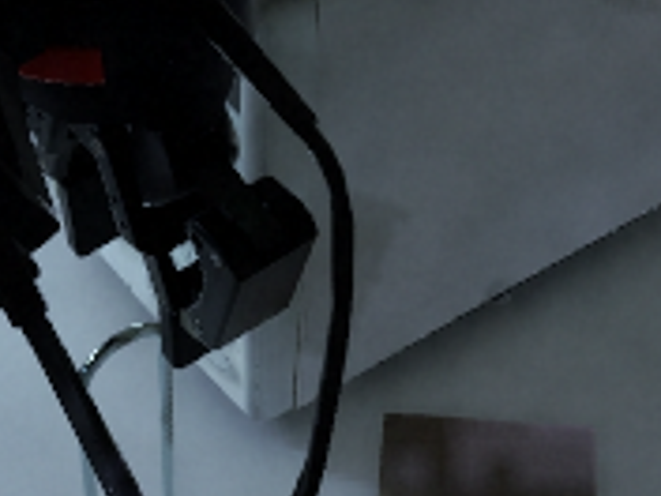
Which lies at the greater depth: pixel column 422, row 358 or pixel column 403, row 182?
pixel column 422, row 358
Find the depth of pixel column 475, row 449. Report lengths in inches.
approx. 36.7 inches
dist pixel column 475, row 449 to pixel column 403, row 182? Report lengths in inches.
approx. 6.8 inches
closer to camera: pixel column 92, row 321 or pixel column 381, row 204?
pixel column 381, row 204
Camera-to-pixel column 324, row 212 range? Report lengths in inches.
approx. 31.7 inches
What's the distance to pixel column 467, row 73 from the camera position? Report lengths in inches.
approx. 31.2 inches
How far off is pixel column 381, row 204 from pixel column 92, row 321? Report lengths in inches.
approx. 8.3 inches
